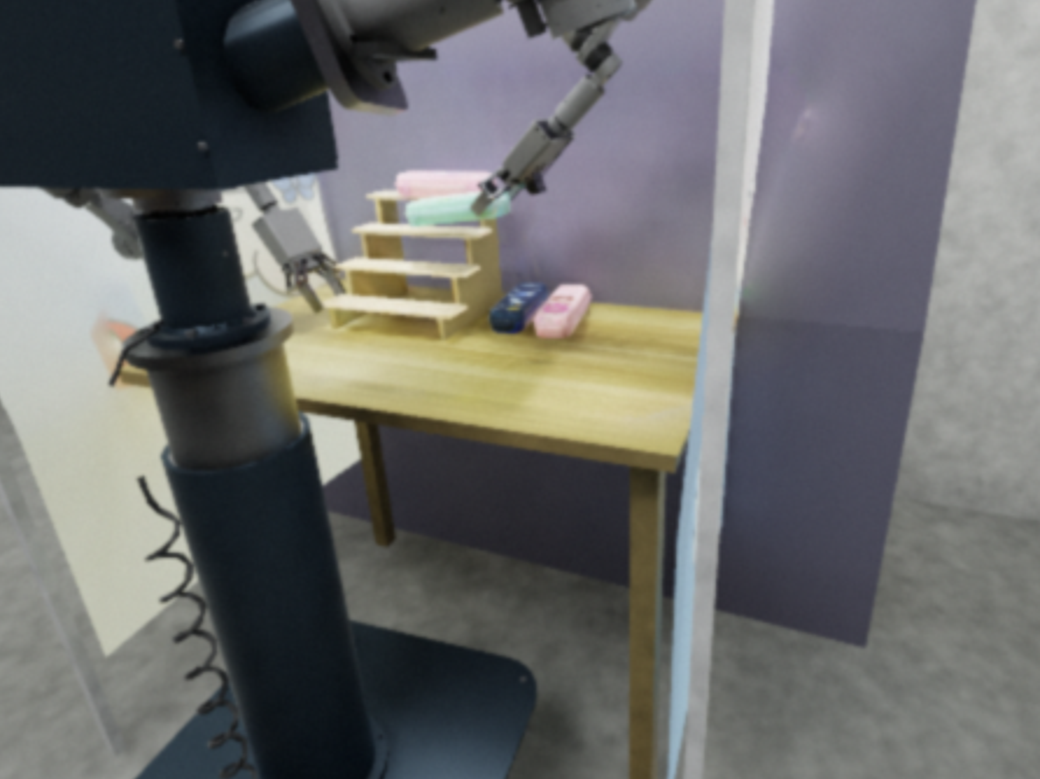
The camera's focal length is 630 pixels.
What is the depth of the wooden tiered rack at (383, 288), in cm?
129.9
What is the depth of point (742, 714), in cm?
125.9
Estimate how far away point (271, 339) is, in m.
0.653
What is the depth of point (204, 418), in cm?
64.2
